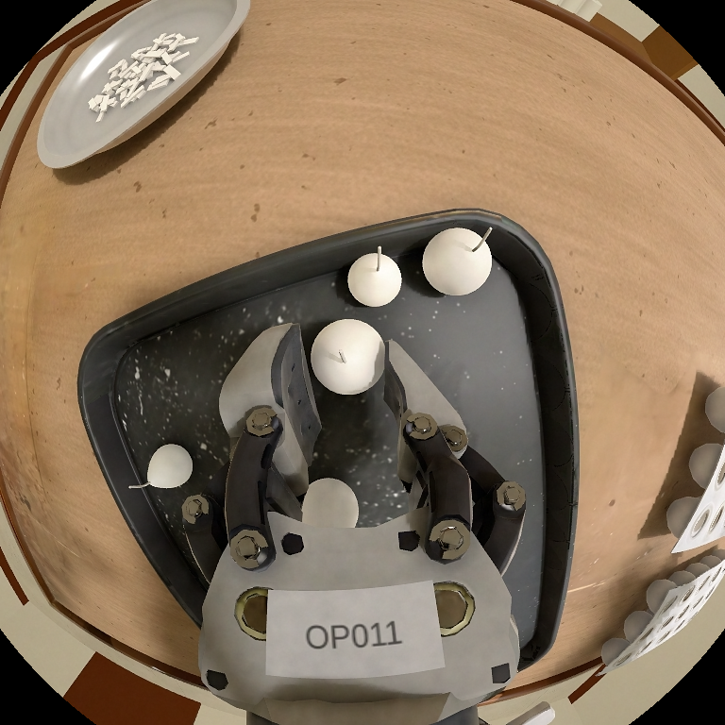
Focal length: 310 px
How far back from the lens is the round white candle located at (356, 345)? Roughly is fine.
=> The round white candle located at (356, 345) appears at a camera distance of 11cm.
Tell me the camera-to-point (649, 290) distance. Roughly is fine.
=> The z-distance from the camera to point (649, 290) is 16cm.
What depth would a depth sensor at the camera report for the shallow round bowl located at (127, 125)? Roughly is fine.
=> Relative to the camera, the shallow round bowl located at (127, 125) sits at a depth of 11cm.
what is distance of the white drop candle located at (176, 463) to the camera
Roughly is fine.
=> Along the camera's viewing axis, the white drop candle located at (176, 463) is 14cm out.
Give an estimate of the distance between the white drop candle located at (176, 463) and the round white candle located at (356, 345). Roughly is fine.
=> In the real scene, the white drop candle located at (176, 463) and the round white candle located at (356, 345) are separated by 12cm, point to point.
